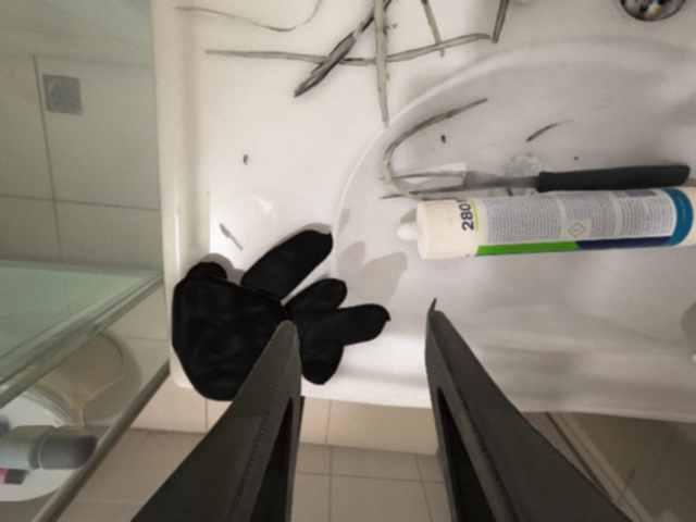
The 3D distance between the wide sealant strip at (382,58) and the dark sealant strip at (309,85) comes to five centimetres.
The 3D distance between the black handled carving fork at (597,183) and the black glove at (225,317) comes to thirty centimetres.
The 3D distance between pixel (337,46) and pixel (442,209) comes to fourteen centimetres.
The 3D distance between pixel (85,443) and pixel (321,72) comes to twenty-seven centimetres.
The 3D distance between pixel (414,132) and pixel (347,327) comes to fifteen centimetres.
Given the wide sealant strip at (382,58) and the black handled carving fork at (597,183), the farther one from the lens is the black handled carving fork.
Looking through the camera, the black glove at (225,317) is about twenty-five centimetres away.
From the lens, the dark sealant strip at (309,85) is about twenty-three centimetres away.
